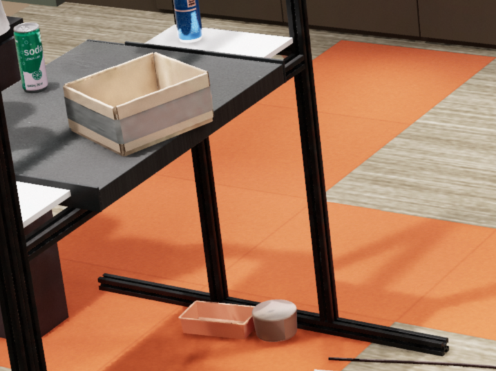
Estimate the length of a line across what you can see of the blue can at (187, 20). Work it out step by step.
Real size ≈ 5.2 cm
Edge pixels: (175, 22), (200, 19)
Apparent size = √((200 − 175)² + (22 − 19)²) = 25 px
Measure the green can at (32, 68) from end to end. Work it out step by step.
Real size ≈ 14.2 cm
Edge pixels: (25, 23), (36, 93)
Apparent size = √((36 − 25)² + (93 − 23)²) = 71 px
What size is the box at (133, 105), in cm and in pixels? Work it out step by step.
Real size ≈ 28.3 cm
Edge pixels: (70, 128), (209, 78)
Apparent size = √((209 − 70)² + (128 − 78)²) = 148 px
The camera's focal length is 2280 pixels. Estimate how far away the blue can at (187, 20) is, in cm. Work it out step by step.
Distance = focal length × real size / apparent size = 2280 × 5.2 / 25 = 474.2 cm
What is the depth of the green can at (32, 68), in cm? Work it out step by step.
Distance = focal length × real size / apparent size = 2280 × 14.2 / 71 = 456.0 cm
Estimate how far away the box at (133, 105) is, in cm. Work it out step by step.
Distance = focal length × real size / apparent size = 2280 × 28.3 / 148 = 436.0 cm
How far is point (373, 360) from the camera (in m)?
4.836
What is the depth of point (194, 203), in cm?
570.7
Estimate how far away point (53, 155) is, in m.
4.267
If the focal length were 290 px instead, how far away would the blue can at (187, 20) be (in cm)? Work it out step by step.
Distance = focal length × real size / apparent size = 290 × 5.2 / 25 = 60.3 cm
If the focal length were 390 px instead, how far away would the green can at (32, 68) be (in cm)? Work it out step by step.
Distance = focal length × real size / apparent size = 390 × 14.2 / 71 = 78.0 cm
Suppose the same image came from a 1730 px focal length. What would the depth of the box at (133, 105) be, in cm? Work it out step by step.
Distance = focal length × real size / apparent size = 1730 × 28.3 / 148 = 330.8 cm
